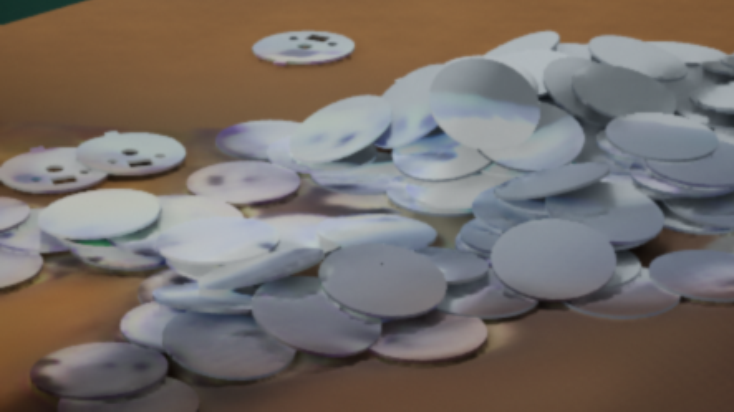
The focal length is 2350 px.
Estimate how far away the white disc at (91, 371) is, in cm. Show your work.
Real size ≈ 5.4 cm
Endpoints: (29, 371), (167, 371)
Size in the image = 167 - 29 = 138 px
Distance from the camera = focal length * real size / size in the image = 2350 * 5.4 / 138 = 92.0 cm
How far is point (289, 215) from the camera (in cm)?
106.9
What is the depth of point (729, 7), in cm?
137.6
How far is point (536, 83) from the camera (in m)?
1.143
